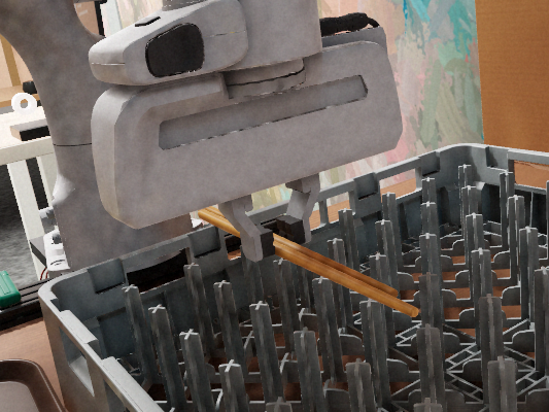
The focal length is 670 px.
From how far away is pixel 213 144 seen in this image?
37.5 centimetres

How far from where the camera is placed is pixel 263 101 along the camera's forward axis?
38.9 centimetres

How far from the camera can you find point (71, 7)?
0.651 m

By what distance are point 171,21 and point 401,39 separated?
3.092 feet

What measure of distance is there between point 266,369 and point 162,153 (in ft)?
0.594

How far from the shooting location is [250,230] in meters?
0.408

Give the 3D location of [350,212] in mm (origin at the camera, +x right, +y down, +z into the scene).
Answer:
(70, 6, 614)

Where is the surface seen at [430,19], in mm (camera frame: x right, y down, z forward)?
(263, -317, 1129)

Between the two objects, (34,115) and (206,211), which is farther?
(34,115)

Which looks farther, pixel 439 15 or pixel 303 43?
pixel 439 15

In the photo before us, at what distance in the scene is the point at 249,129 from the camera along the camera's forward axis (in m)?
0.385

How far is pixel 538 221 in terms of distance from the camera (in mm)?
703

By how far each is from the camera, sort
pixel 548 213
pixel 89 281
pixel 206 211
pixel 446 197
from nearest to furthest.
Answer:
pixel 206 211 < pixel 89 281 < pixel 548 213 < pixel 446 197

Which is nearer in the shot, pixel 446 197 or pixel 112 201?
pixel 112 201

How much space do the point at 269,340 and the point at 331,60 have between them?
192 mm

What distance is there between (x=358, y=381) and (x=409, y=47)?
36.88 inches

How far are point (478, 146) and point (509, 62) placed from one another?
0.942 ft

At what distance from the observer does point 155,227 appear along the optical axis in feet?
2.378

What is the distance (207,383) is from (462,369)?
183 millimetres

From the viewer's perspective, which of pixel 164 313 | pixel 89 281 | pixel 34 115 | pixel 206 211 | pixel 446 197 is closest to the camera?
pixel 164 313

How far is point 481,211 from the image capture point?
2.457ft

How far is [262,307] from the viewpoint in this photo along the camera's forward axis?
1.483 ft

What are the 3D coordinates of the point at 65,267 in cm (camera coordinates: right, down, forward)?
(-22.8, 6.7, 73.0)
